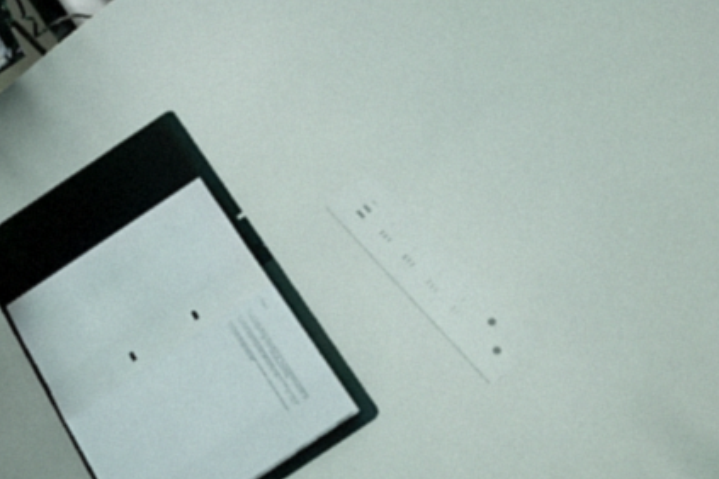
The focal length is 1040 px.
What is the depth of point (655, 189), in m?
1.193
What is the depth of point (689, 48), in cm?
124.0
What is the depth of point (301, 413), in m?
1.185
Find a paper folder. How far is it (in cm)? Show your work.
Location: (121, 245)
Opposite edges: (55, 410), (276, 261)
Span in pixels = √((276 - 55)² + (410 - 261)²) = 267 px
Physical span ≈ 32.3 cm
Depth = focal length × physical span / span in pixels = 1040 × 32.3 / 267 = 125.8 cm
